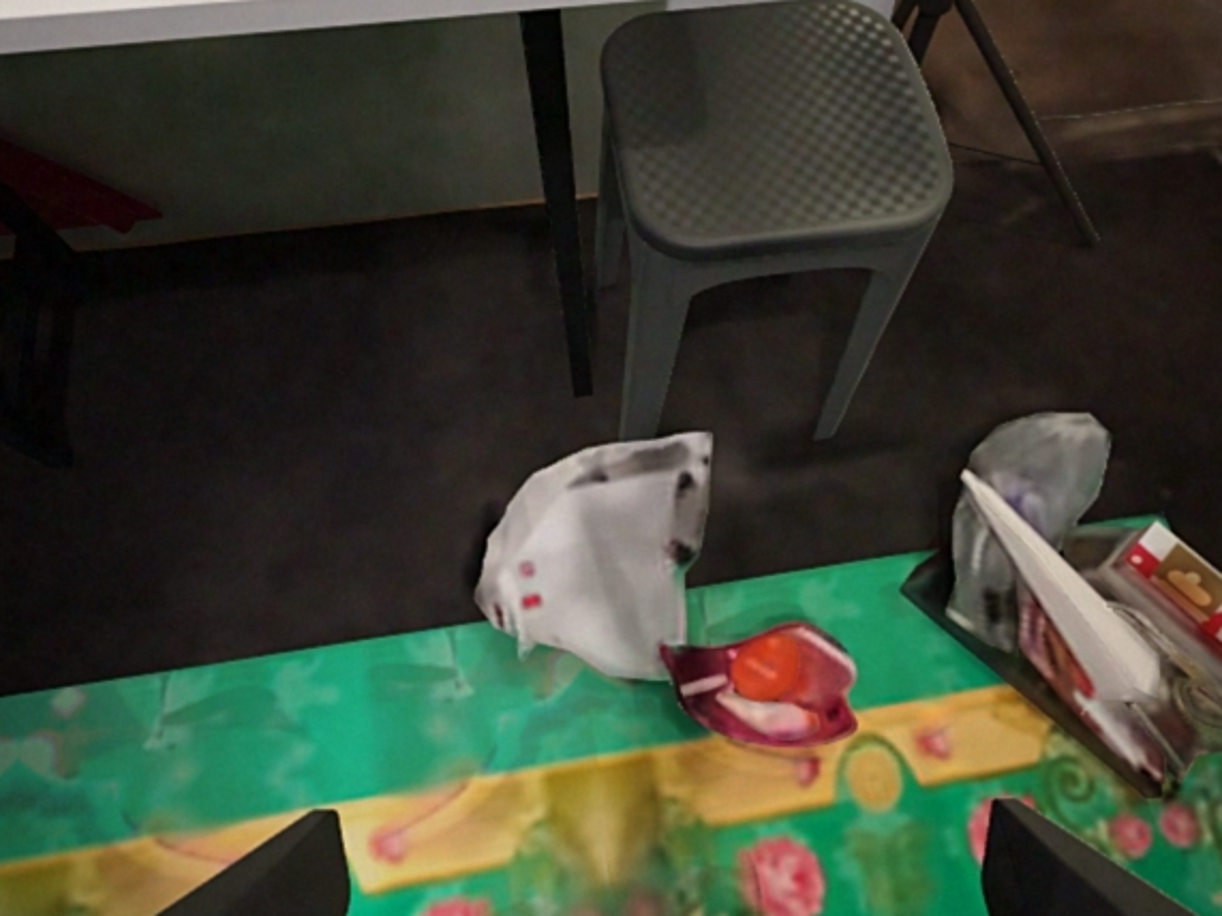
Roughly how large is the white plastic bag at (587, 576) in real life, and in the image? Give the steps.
Physical size ≈ 22.1 cm
Opposite edges: (575, 652), (609, 445)
Size in pixels = √((609 - 575)² + (652 - 445)²) = 210 px
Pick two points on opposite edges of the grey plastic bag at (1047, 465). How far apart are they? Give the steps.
Physical size ≈ 13.0 cm
Opposite edges: (1010, 507), (1093, 417)
Size in pixels = √((1093 - 1010)² + (507 - 417)²) = 122 px
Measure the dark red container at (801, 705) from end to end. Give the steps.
Physical size ≈ 18.7 cm
Opposite edges: (680, 706), (856, 674)
Size in pixels = √((856 - 680)² + (706 - 674)²) = 179 px
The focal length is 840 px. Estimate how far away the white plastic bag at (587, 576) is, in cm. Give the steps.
Depth = focal length × physical size / size in pixels = 840 × 22.1 / 210 = 88.4 cm
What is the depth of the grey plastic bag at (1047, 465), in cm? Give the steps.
Depth = focal length × physical size / size in pixels = 840 × 13.0 / 122 = 89.5 cm
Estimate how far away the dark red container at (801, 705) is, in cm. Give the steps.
Depth = focal length × physical size / size in pixels = 840 × 18.7 / 179 = 87.8 cm
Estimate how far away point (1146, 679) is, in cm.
85.6
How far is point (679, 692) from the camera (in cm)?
89.3
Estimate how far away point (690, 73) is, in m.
0.706
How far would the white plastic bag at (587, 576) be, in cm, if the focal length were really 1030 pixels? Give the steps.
Depth = focal length × physical size / size in pixels = 1030 × 22.1 / 210 = 108.4 cm
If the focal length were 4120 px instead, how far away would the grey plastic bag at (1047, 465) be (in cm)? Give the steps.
Depth = focal length × physical size / size in pixels = 4120 × 13.0 / 122 = 439.0 cm
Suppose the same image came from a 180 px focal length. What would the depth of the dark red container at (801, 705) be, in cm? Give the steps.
Depth = focal length × physical size / size in pixels = 180 × 18.7 / 179 = 18.8 cm
